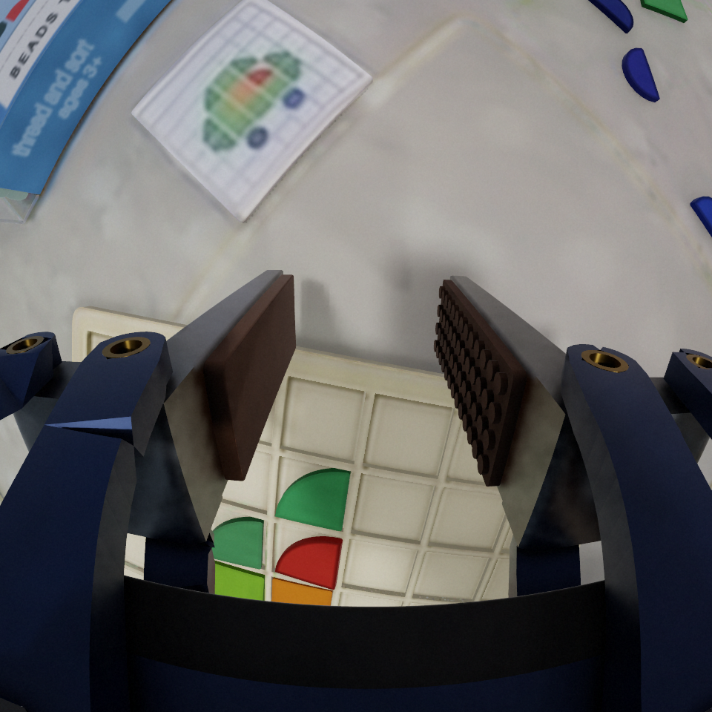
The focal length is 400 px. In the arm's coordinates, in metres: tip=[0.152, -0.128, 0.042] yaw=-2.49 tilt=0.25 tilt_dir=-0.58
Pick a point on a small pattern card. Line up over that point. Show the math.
Small pattern card: pixel (248, 117)
Where the gripper would land: (373, 307)
Gap right in the picture ≈ -0.047 m
Gap up in the picture ≈ 0.067 m
Picture right, in the arm's axes = (cos(yaw), sin(yaw)) = (cos(-2.49), sin(-2.49)) = (-0.795, -0.606)
Picture up, in the arm's axes = (-sin(yaw), cos(yaw)) = (0.606, -0.795)
Move = gap right · picture right + gap up · picture up = -0.047 · (-0.795, -0.606) + 0.067 · (0.606, -0.795) = (0.078, -0.025) m
New position = tip + move = (0.152, -0.128) + (0.078, -0.025) = (0.230, -0.153) m
Distance to move = √(0.078² + (-0.025)²) = 0.082 m
Lined up before the move (within 0.02 m)? 0.082 ≥ 0.02, so no
